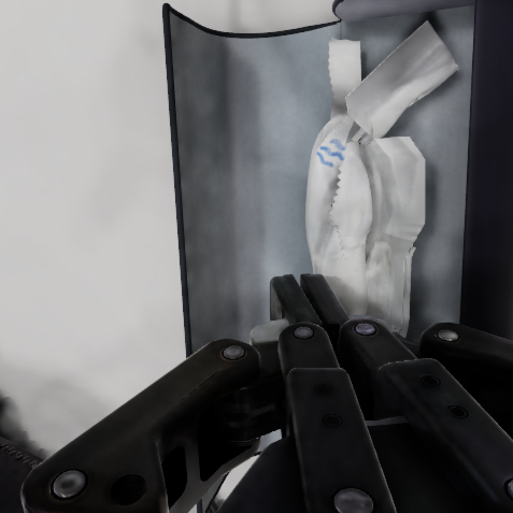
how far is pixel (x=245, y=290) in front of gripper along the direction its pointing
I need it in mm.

around 27 mm

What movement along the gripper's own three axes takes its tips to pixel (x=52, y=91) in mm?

left by 94 mm / up by 61 mm / forward by 99 mm

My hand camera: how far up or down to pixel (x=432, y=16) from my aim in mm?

up by 87 mm

